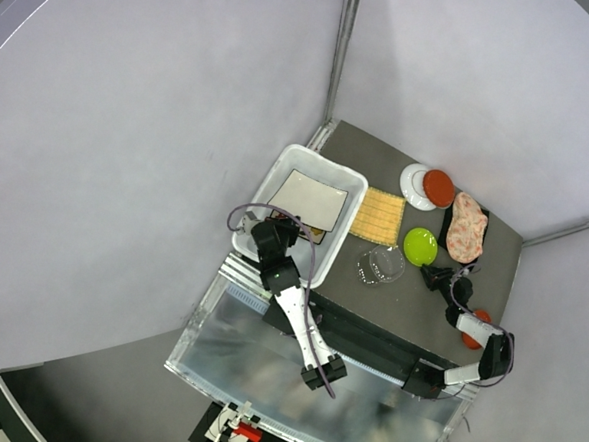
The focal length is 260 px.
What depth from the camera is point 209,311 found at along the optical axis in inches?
35.08

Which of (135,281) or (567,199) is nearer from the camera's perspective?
(135,281)

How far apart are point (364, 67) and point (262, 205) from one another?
24.87 inches

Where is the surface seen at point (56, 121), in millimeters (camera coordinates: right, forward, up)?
(-239, 170, 100)

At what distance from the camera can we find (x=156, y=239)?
465mm

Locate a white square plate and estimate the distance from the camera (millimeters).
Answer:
[321, 212], 828 millimeters

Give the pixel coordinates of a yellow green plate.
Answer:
(424, 240)

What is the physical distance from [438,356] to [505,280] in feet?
1.586

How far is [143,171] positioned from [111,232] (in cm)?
10.7

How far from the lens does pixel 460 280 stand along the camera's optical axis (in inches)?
28.96

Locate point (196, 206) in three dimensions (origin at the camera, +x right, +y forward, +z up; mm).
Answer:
(-220, 557, 32)

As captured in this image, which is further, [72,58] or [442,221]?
[442,221]

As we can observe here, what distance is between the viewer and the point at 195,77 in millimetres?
329

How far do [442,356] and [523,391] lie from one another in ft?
1.299

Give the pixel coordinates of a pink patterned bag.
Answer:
(472, 231)

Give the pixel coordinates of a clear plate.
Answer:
(387, 259)

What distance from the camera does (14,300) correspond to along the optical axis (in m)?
0.181

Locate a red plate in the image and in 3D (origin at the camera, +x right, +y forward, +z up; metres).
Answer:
(439, 186), at (0.605, 0.969, 0.146)

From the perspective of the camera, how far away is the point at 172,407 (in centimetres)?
140.5

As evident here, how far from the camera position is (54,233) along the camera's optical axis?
8.88 inches

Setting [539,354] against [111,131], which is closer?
[111,131]

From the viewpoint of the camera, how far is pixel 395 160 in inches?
41.35
